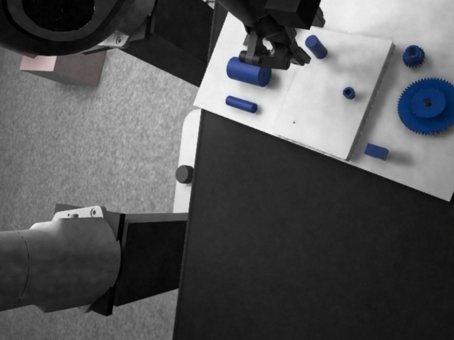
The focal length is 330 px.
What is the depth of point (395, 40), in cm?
39.9
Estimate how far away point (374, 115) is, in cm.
39.7
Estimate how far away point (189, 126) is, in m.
1.28
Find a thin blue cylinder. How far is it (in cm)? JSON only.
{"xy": [240, 104], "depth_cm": 48.0}
